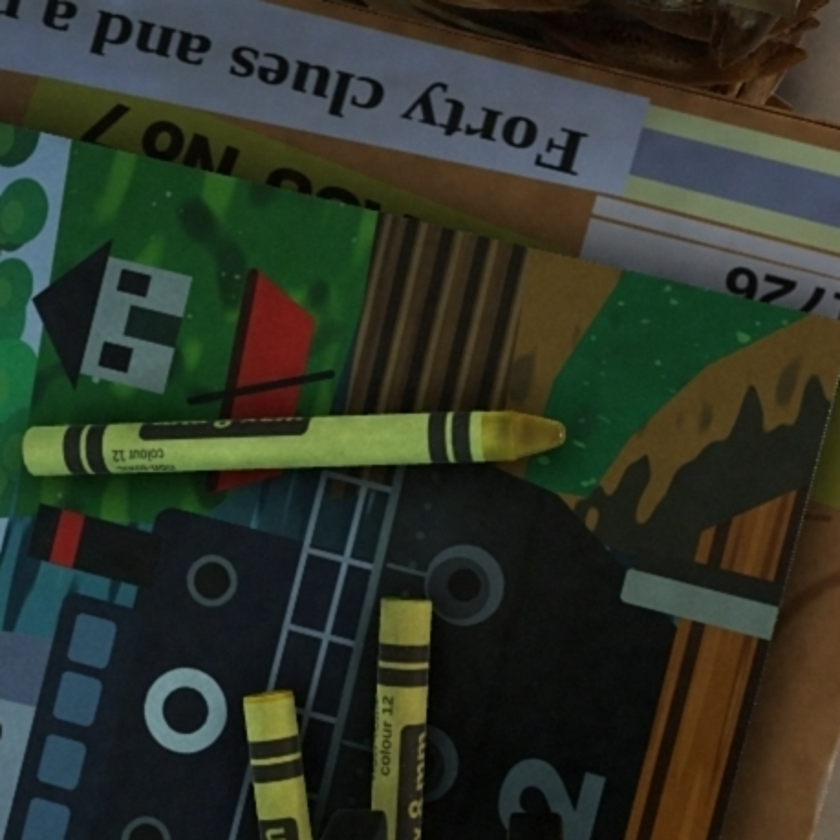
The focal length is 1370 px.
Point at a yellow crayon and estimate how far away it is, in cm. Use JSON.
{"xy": [107, 449], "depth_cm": 22.1}
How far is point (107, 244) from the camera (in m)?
0.230
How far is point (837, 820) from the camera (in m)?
0.280
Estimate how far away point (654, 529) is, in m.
0.220
